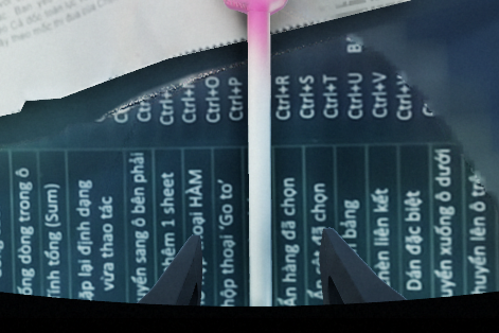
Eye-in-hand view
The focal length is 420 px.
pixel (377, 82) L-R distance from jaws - right 4.6 cm
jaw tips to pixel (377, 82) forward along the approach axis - 5.5 cm
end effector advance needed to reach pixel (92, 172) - 4.2 cm
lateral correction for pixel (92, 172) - left
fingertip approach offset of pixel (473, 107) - 4.7 cm
